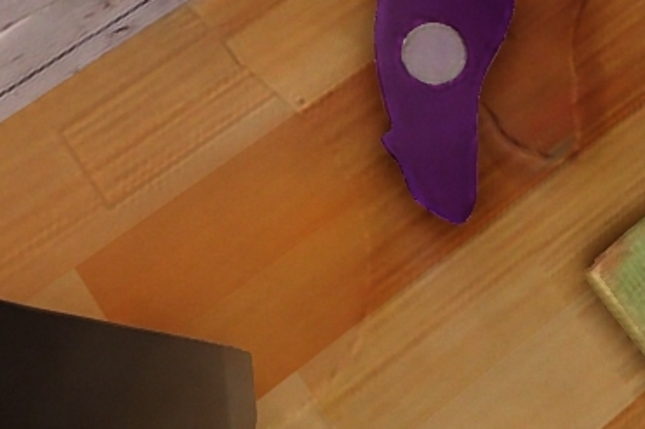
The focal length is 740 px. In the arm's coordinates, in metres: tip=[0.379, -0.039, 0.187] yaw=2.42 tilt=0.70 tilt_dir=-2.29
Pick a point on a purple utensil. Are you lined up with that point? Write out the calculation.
Purple utensil: pixel (425, 87)
Going straight down, the gripper lands at: (422, 368)
Offset right in the picture ≈ 0.001 m
Offset up in the picture ≈ 0.076 m
Picture right, in the arm's axes = (cos(yaw), sin(yaw)) = (cos(2.42), sin(2.42)) = (-0.751, 0.661)
Picture up, in the arm's axes = (-sin(yaw), cos(yaw)) = (-0.661, -0.751)
Move = offset right × picture right + offset up × picture up = 0.001 × (-0.751, 0.661) + 0.076 × (-0.661, -0.751) = (-0.051, -0.056) m
Target = tip + move = (0.379, -0.039) + (-0.051, -0.056) = (0.328, -0.095) m
Length of the move = √((-0.051)² + (-0.056)²) = 0.076 m
Lined up (within 0.02 m)? 0.076 ≥ 0.02, so no
